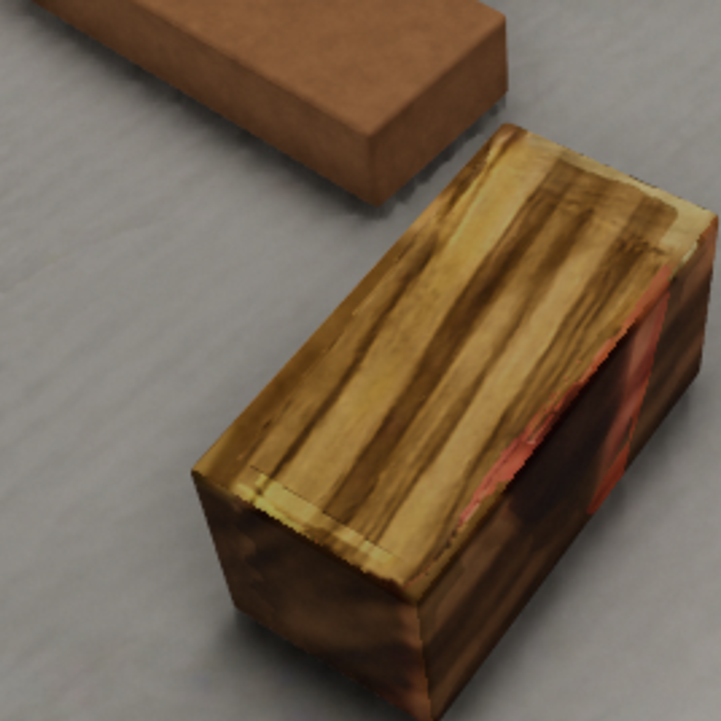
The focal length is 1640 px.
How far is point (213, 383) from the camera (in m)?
0.211
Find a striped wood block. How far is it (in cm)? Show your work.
Position in the image: (496, 410)
Edge pixels: (284, 637), (628, 174)
Size in the image = √((628 - 284)² + (637 - 174)²) = 577 px
Actual size ≈ 6.5 cm
Distance = focal length × actual size / size in the image = 1640 × 6.5 / 577 = 18.5 cm
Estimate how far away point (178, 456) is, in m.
0.205
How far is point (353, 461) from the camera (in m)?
0.167
